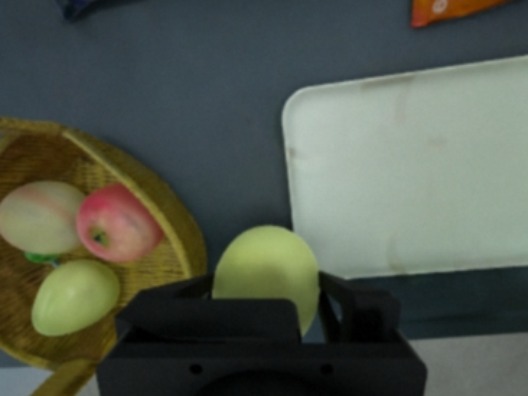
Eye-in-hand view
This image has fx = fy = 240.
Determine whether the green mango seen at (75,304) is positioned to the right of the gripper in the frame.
No
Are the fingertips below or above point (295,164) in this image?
Below
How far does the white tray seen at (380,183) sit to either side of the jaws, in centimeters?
12.6 centimeters right
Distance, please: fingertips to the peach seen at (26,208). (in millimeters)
246 millimeters
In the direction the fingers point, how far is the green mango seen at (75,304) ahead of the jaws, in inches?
2.6 inches
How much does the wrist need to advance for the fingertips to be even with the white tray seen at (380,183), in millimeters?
108 millimeters
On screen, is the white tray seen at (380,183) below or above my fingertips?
Above
